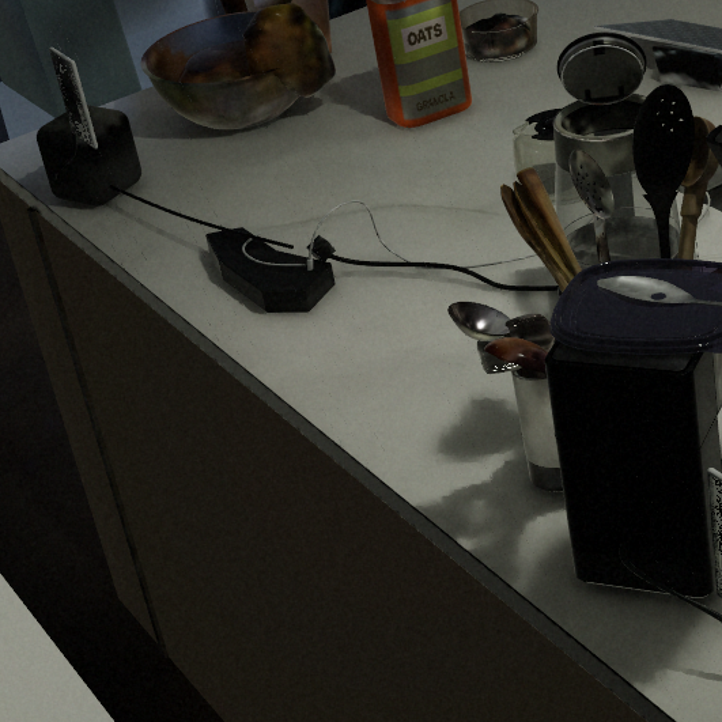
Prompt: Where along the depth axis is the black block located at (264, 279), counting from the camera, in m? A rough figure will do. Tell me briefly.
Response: Approximately 2.3 m.

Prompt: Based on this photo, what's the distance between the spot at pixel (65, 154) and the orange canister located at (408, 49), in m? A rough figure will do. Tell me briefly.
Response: ~0.5 m

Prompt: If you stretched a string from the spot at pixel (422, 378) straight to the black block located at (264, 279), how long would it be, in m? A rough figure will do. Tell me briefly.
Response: Around 0.3 m, point to point.

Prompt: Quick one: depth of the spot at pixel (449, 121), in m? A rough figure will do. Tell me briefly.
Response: Roughly 2.7 m from the viewpoint.

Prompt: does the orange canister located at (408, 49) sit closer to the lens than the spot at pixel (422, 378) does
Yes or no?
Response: no

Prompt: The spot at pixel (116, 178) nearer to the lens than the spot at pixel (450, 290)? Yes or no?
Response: no

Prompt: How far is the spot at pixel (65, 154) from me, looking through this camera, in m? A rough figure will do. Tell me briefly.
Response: 2.6 m.

